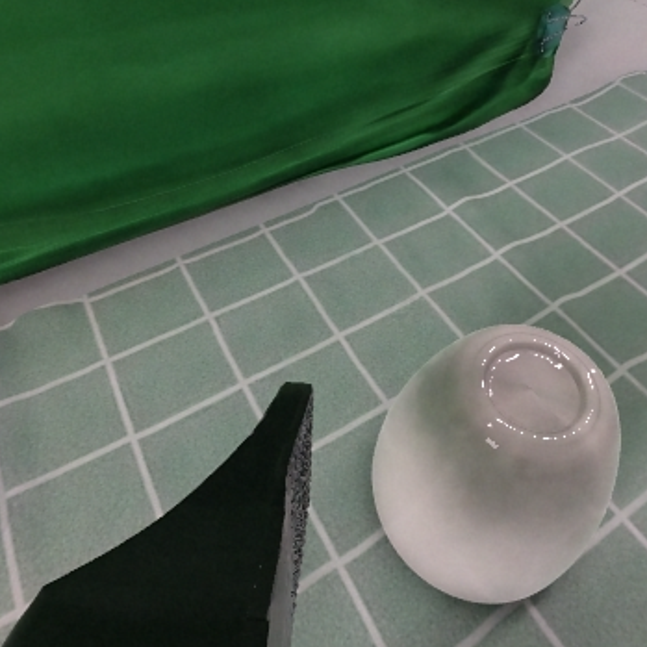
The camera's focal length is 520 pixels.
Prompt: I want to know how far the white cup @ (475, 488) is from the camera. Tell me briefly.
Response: Close to 0.137 metres.

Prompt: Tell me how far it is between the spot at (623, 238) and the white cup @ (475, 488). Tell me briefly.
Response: My estimate is 0.198 metres.

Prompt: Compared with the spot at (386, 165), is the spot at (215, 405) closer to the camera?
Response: yep

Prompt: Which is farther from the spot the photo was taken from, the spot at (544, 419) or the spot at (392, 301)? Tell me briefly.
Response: The spot at (392, 301), it's more distant.

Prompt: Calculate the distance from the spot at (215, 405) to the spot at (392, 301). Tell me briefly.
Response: 0.093 metres or so.

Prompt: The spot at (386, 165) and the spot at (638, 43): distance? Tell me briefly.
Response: I'd say 0.265 metres.

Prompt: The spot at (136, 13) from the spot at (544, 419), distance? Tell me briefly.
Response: Estimated: 0.212 metres.

